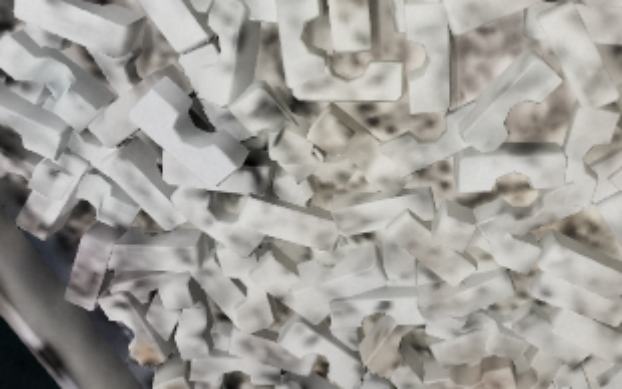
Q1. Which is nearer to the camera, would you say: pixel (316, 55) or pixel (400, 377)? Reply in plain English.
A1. Closer: pixel (316, 55)

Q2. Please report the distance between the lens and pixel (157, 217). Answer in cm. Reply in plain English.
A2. The depth is 10.9 cm.

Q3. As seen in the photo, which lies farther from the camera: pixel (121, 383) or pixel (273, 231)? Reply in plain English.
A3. Pixel (121, 383) is the farther one.

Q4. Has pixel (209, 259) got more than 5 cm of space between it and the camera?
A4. yep

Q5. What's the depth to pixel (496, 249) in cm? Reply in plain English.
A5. I'd estimate 9.5 cm.

